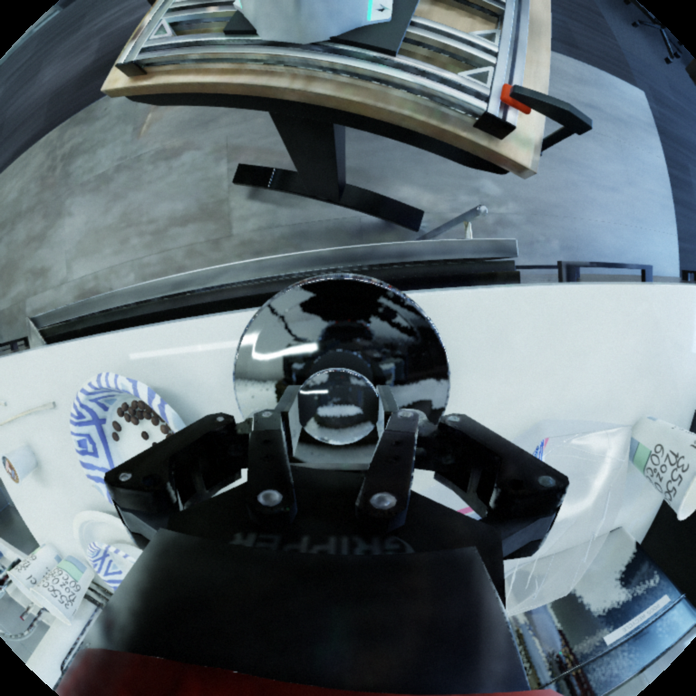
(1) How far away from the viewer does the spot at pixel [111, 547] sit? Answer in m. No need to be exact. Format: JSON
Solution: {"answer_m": 0.23}
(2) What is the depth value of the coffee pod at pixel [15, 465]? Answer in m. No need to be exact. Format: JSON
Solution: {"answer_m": 0.21}
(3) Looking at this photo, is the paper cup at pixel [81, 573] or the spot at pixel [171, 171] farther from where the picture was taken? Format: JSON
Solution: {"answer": "spot at pixel [171, 171]"}
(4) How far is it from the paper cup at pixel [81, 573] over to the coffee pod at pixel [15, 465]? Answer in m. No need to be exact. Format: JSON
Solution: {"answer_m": 0.23}
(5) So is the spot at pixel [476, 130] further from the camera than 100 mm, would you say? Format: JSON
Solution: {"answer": true}
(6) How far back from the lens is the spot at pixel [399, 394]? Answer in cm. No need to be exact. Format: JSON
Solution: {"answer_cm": 17}
